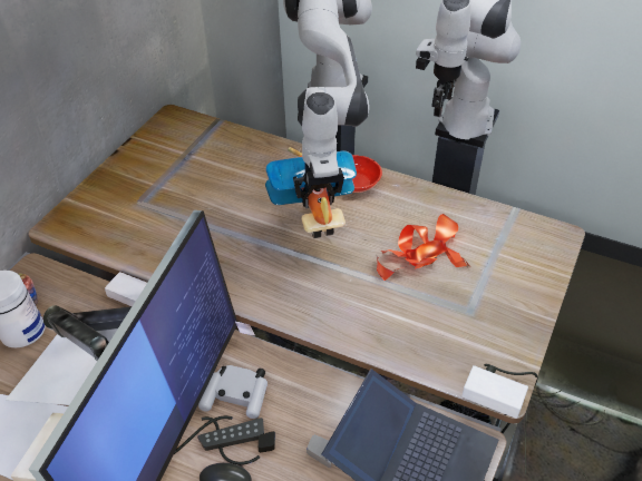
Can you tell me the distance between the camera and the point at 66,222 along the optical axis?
2.225m

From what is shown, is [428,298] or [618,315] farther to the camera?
[618,315]

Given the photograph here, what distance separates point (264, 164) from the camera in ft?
7.935

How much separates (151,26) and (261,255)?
897 mm

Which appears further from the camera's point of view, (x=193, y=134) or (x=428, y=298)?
(x=193, y=134)

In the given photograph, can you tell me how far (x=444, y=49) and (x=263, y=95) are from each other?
1.517 metres

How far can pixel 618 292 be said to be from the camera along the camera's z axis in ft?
10.426

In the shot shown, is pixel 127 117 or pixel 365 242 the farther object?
pixel 127 117

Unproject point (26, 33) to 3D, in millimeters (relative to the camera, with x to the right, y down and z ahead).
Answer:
(-771, -542, 1979)

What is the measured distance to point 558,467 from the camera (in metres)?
2.599

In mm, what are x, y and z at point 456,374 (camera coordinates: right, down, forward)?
(337, 334, 1837)

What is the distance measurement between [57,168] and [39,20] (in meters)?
0.442

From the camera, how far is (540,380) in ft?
9.378

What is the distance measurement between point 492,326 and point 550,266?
0.296 metres

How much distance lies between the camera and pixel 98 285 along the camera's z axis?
2.098 m

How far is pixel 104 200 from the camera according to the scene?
2291 millimetres

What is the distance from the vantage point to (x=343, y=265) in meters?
2.100
